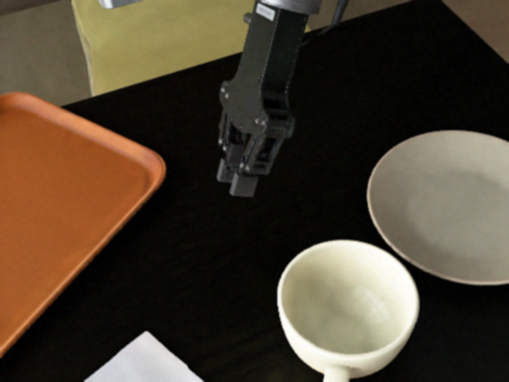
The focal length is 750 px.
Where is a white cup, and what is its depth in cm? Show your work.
Position in the image: (335, 319)
Endpoints: (318, 244), (380, 370)
Span in pixels = √((380 − 318)² + (370 − 244)²) = 140 px
Real span ≈ 10.4 cm
Distance from the camera = focal length × real span ÷ span in pixels = 750 × 10.4 ÷ 140 = 55.7 cm
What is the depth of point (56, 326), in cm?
61.3
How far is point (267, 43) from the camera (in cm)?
54.9
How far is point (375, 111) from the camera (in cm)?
77.1
